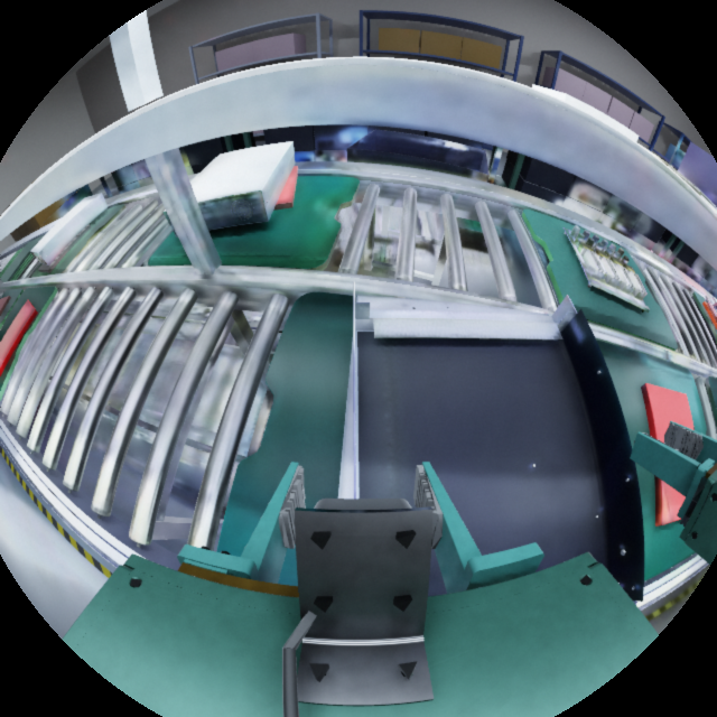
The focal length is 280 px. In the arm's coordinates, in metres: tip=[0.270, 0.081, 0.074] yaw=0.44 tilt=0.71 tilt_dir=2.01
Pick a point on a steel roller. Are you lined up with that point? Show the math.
Steel roller: at (238, 401)
Spot straight below the gripper: (359, 492)
Error right in the picture ≈ -0.179 m
Error up in the picture ≈ 0.130 m
Picture right, in the arm's axes = (cos(yaw), sin(yaw)) = (cos(0.44), sin(0.44)) = (0.905, 0.426)
Picture up, in the arm's axes = (-sin(yaw), cos(yaw)) = (-0.426, 0.905)
Move = error right × picture right + error up × picture up = -0.179 × (0.905, 0.426) + 0.130 × (-0.426, 0.905) = (-0.217, 0.041) m
New position = tip + move = (0.270, 0.081) + (-0.217, 0.041) = (0.053, 0.122) m
Length of the move = √((-0.217)² + 0.041²) = 0.221 m
Lined up (within 0.02 m)? 0.221 ≥ 0.02, so no
